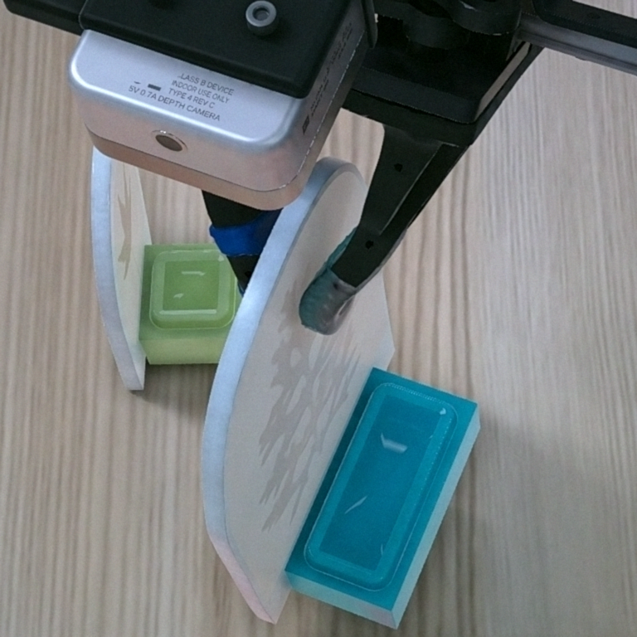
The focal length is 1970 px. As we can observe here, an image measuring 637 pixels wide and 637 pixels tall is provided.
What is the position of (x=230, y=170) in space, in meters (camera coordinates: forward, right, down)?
(0.332, -0.015, -0.025)

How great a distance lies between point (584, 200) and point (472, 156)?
0.038 metres

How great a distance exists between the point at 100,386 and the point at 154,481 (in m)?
0.036

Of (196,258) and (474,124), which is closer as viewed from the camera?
(474,124)

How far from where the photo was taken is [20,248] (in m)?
0.625

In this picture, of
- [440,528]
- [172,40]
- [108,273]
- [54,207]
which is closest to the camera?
[172,40]

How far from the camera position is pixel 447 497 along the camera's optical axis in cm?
54.8

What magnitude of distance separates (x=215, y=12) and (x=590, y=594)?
0.920 ft

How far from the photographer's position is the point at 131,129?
1.095 feet

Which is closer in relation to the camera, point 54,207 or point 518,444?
point 518,444

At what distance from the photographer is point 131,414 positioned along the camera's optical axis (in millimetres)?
597

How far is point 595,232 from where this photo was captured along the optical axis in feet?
1.989

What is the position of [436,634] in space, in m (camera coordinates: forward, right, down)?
(0.559, 0.034, 0.090)

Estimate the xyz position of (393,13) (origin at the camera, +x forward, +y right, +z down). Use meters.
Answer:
(0.388, 0.015, -0.060)

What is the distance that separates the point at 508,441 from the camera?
22.86 inches

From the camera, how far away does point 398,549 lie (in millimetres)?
527

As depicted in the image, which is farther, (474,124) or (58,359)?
(58,359)

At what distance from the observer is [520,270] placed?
0.603 m

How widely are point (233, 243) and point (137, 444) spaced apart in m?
0.167

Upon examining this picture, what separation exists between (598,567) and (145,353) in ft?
0.490

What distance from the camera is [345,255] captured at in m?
0.427

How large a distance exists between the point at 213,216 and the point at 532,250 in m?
0.191

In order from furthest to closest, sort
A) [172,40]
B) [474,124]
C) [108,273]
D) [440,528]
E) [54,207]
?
[54,207] > [440,528] > [108,273] > [474,124] > [172,40]
